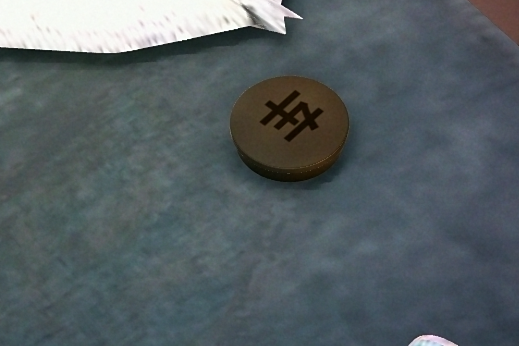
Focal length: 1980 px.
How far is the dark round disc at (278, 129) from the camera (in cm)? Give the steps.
Real span ≈ 5.2 cm
Endpoints: (230, 129), (348, 129)
Span in pixels = 348 − 230 = 118 px
Depth = focal length × real span / span in pixels = 1980 × 5.2 / 118 = 87.3 cm
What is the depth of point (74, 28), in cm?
92.0
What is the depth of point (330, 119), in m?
0.878
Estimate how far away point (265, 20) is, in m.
0.919
